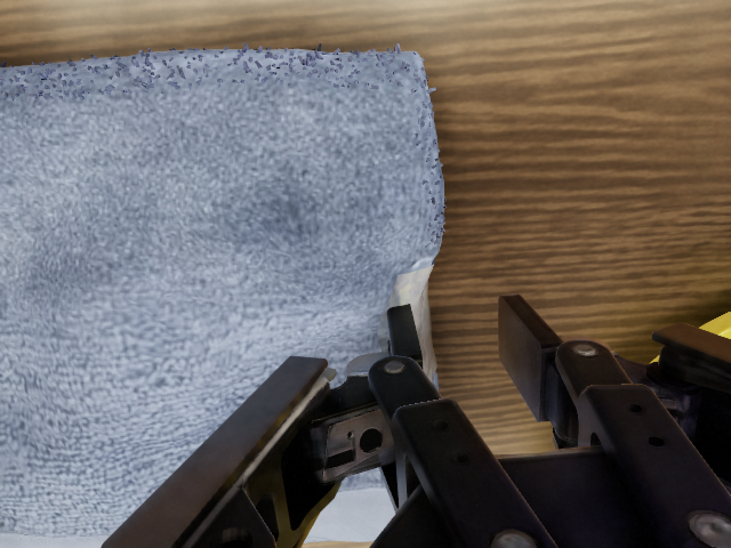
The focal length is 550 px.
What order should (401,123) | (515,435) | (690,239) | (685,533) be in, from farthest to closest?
(515,435), (690,239), (401,123), (685,533)

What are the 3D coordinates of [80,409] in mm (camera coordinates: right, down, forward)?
(-80, 38, 153)

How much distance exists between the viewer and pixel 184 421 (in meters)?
0.162

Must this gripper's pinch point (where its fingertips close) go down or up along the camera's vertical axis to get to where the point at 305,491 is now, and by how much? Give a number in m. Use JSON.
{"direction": "down", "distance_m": 0.031}

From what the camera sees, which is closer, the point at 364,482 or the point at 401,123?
the point at 401,123

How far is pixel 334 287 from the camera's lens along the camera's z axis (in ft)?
0.492

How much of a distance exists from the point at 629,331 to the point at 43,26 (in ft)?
0.684

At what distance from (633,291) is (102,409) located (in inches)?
6.82

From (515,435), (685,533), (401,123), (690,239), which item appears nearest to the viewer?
(685,533)

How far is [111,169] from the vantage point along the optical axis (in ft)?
0.459

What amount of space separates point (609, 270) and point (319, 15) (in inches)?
4.88

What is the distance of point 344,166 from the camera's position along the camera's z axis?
5.32 inches

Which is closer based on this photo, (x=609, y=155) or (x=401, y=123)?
(x=401, y=123)

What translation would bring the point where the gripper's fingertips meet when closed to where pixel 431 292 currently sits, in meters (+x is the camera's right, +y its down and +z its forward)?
(-0.005, -0.010, 0.015)

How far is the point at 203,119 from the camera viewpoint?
136 millimetres

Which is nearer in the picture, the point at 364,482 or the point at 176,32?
the point at 176,32

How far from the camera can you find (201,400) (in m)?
0.159

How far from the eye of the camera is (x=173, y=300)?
0.144 meters

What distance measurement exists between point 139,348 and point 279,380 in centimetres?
5.5

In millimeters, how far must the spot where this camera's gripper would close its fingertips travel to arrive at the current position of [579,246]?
53

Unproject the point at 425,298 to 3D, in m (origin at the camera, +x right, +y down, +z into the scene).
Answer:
(0.020, 0.008, 0.182)

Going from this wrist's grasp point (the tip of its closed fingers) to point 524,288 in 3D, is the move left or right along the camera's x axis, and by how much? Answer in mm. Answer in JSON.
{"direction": "right", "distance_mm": 27}

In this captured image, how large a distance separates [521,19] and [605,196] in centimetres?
6.2

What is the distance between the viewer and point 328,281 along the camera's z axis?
0.148 metres

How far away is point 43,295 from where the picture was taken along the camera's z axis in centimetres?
14.7

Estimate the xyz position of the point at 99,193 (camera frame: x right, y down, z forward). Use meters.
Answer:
(-0.069, -0.021, 0.141)

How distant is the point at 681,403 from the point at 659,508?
0.051 metres
